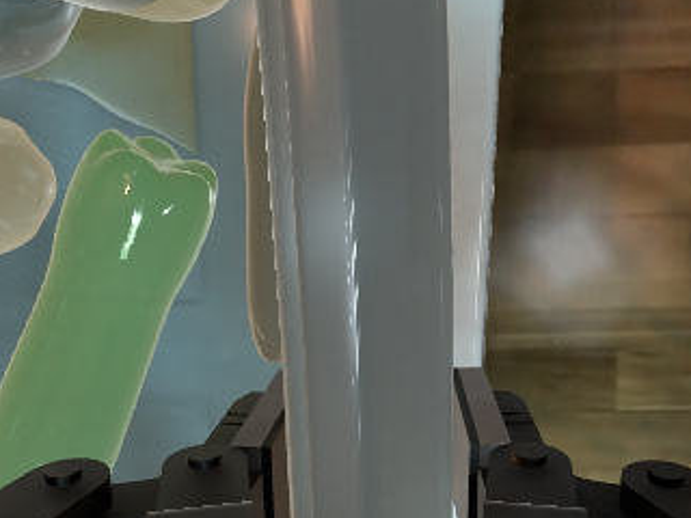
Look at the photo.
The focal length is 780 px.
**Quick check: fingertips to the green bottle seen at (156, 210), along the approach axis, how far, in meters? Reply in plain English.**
In the pointing direction, the distance still to close between the jaws and the green bottle seen at (156, 210) is 0.154 m.

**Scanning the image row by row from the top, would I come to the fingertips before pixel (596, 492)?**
Yes.

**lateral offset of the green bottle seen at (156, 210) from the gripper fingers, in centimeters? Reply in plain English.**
With respect to the gripper tips, the lateral displacement of the green bottle seen at (156, 210) is 8.5 cm to the left.

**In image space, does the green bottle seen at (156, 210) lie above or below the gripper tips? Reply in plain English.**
In the image, the green bottle seen at (156, 210) is above the gripper tips.

